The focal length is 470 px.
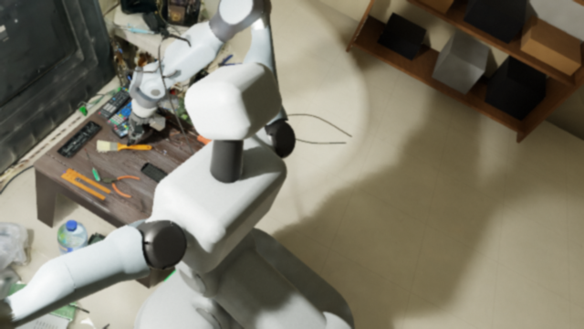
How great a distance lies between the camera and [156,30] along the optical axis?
7.197 feet

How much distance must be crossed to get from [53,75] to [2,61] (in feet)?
0.87

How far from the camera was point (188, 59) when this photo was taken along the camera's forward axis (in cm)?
125.4

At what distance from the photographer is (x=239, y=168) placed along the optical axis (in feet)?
3.42

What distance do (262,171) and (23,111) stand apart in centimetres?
112.1

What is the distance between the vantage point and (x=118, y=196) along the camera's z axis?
4.813 ft

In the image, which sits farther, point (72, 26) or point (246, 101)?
point (72, 26)

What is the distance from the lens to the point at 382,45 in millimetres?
2901

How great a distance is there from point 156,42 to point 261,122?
4.912ft

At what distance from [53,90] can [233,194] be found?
117.2 centimetres

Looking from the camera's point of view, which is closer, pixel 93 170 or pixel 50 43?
pixel 93 170

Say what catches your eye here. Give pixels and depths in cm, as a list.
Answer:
- orange u-shaped strip (71,177): 145.4 cm
- orange paint brush (116,147): 155.6 cm
- black remote (111,109): 163.1 cm

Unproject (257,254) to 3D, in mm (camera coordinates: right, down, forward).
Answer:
(-97, 255, 1337)

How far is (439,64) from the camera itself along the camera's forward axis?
2830 mm

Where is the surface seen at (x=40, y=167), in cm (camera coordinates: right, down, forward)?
(-77.3, 1.0, 144.6)

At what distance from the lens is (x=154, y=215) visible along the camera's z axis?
3.269ft

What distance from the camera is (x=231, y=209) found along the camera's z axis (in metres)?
1.02

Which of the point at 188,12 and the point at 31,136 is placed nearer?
the point at 31,136
